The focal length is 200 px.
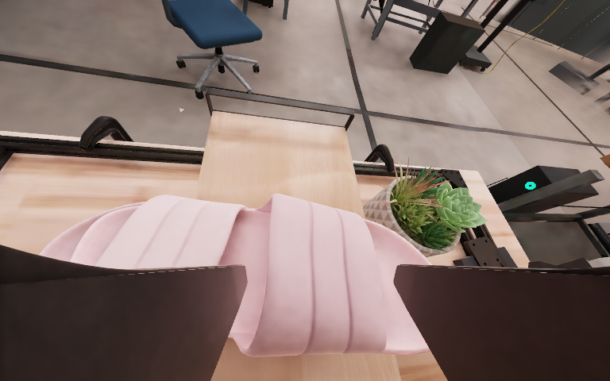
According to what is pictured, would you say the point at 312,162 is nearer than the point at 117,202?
Yes

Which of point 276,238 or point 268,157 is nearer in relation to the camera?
point 276,238

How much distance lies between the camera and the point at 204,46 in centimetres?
121.8

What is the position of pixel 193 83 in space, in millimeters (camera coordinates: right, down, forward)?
(-915, -876, 1598)

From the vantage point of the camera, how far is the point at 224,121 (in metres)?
0.262

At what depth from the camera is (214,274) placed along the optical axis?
0.209 ft

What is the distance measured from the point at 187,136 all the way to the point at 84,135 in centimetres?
116.9

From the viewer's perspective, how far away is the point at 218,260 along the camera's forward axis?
0.125 metres

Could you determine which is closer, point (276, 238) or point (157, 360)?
point (157, 360)

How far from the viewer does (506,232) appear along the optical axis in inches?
19.42

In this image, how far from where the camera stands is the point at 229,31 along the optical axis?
50.24 inches

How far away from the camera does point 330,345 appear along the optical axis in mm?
102

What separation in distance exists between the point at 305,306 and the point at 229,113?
0.260 metres

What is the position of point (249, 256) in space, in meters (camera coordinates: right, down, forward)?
(-0.043, 0.051, 0.151)

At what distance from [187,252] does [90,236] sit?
0.074m

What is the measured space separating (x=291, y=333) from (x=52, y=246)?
18.0 centimetres

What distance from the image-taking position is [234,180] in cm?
22.5

